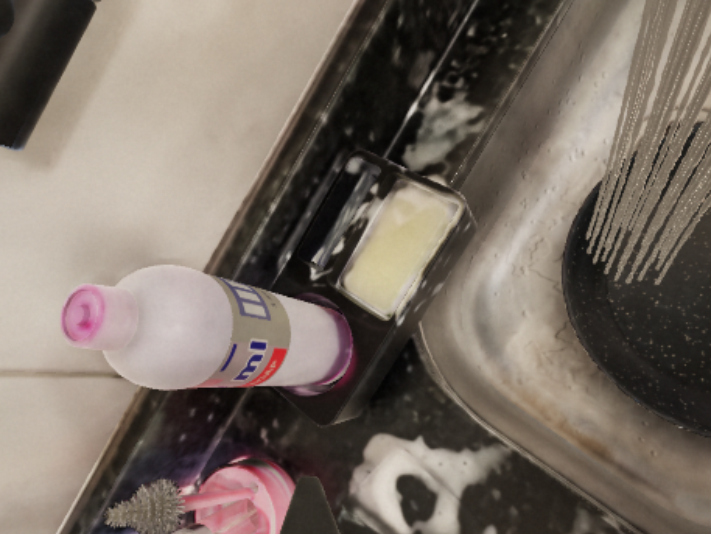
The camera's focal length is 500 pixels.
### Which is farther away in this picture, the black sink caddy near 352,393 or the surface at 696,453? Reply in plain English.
Farther: the surface at 696,453

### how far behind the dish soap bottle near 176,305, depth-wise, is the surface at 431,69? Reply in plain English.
Roughly 230 mm farther from the camera.

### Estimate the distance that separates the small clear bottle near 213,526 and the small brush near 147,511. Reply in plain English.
Around 51 mm, point to point.

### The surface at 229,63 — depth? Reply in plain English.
About 315 mm from the camera.

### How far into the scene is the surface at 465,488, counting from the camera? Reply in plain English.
393 mm.

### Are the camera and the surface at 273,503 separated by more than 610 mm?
No.

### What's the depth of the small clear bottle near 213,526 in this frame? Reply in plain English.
354 mm, roughly.

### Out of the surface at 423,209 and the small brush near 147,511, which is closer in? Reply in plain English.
The small brush near 147,511.

